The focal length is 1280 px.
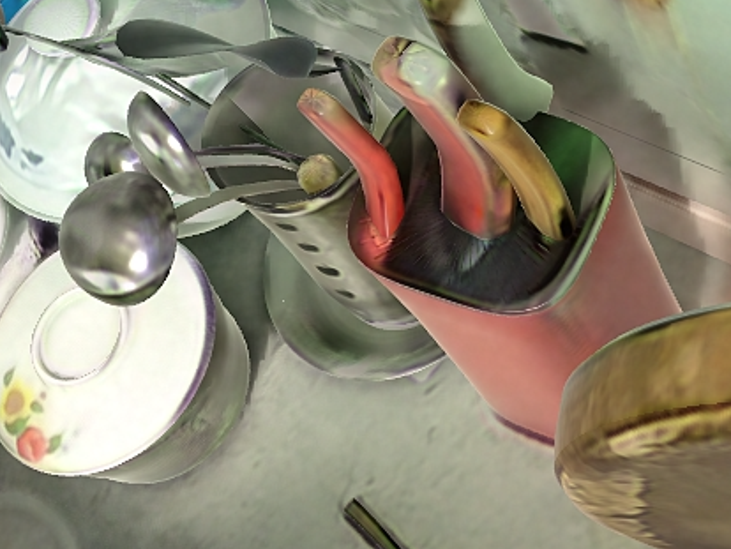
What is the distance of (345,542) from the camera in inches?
31.05

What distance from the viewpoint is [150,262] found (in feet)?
2.047

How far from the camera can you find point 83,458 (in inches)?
30.60

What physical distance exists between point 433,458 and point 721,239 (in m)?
0.220

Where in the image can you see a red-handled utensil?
[331,120]

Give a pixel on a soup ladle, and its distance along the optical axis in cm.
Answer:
[133, 258], 62.4 cm

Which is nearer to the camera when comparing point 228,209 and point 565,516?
point 565,516

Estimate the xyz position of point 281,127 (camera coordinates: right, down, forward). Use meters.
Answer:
(-0.051, -0.089, 0.782)

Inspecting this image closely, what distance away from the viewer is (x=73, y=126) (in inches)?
31.44

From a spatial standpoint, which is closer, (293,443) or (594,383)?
(594,383)

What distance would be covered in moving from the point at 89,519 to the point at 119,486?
0.029 meters

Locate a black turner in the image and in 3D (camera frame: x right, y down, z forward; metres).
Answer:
(173, 41), at (-0.085, -0.104, 0.574)

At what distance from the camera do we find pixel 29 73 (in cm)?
81.8

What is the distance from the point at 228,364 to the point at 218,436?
0.052m

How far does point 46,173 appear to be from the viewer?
0.818 m

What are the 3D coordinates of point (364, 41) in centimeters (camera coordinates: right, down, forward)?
(0.0, -15.1, 82.5)

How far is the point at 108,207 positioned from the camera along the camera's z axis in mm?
633

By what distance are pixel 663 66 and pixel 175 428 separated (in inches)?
14.57

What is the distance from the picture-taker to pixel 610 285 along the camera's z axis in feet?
1.967

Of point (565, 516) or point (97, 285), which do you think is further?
point (565, 516)
